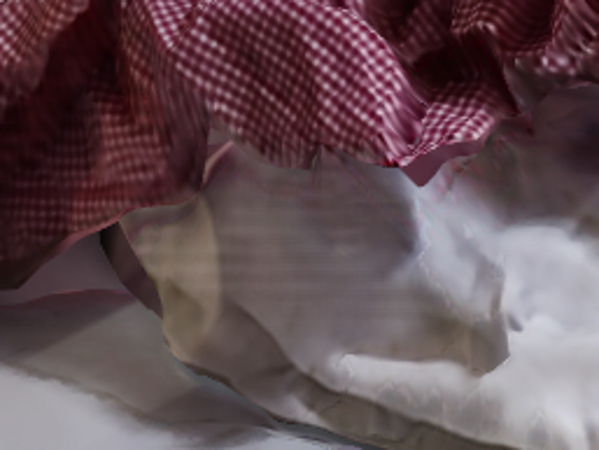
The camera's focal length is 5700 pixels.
- Quick one: depth of the spot at column 420, row 243?
- about 2.19 meters
- I'd like to know the distance between the spot at column 47, row 113 and the spot at column 306, row 115.
- about 0.16 meters
- what depth is the spot at column 129, row 120 at
- about 2.26 meters
